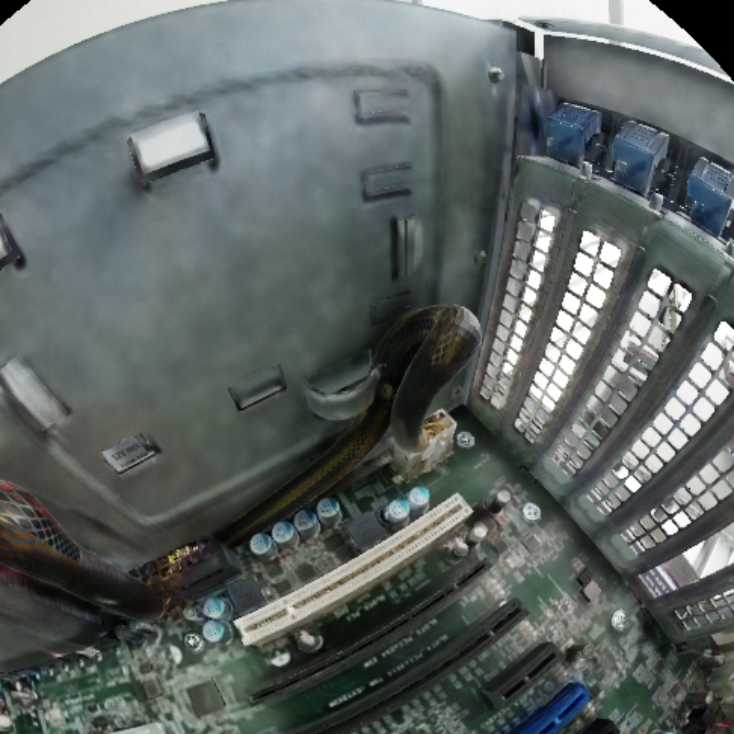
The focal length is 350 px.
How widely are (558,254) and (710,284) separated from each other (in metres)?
0.043

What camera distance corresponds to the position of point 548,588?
0.096 m

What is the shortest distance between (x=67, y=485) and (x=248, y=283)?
71 mm

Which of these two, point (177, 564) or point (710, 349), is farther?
point (710, 349)

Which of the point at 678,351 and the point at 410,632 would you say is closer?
the point at 678,351

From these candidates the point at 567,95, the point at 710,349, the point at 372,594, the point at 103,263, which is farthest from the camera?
the point at 710,349

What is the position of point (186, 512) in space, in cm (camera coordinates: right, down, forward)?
(-6.0, 4.8, 9.9)

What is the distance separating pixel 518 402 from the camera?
0.406 ft

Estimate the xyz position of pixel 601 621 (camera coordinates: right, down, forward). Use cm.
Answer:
(8.8, 8.6, 8.3)

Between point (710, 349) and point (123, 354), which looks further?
point (710, 349)

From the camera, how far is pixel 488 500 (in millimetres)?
122

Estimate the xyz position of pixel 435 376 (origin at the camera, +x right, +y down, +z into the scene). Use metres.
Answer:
(0.017, 0.002, 0.085)

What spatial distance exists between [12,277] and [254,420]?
72 mm

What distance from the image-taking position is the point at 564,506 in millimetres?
119

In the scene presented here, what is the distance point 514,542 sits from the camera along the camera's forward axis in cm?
10.9

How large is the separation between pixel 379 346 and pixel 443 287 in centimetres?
2.7

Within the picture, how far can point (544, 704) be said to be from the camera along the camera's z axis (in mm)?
66

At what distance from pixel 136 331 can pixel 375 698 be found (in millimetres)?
113

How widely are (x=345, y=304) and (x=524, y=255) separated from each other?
0.223 feet

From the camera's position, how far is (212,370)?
0.077m

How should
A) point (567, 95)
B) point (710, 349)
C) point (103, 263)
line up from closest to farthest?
point (103, 263)
point (567, 95)
point (710, 349)

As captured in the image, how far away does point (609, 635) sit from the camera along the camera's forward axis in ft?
0.258

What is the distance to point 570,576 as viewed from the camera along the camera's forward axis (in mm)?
98
